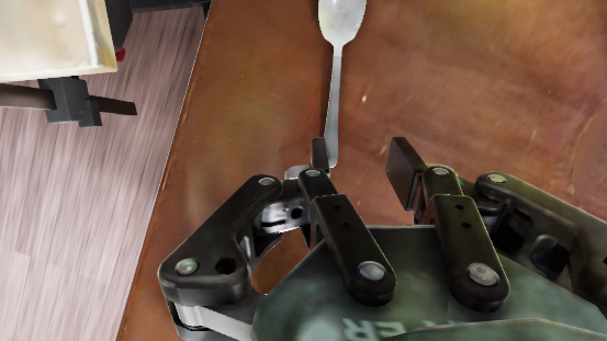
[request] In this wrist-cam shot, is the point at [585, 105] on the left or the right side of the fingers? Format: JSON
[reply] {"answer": "right"}
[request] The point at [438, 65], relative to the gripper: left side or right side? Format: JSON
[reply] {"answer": "right"}
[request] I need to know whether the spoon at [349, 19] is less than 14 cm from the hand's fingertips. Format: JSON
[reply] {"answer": true}
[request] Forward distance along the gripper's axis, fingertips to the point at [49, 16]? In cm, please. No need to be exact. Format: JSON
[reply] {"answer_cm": 8}
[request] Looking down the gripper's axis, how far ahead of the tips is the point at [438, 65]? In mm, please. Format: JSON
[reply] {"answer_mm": 81}
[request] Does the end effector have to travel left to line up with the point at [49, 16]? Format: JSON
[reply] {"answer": true}
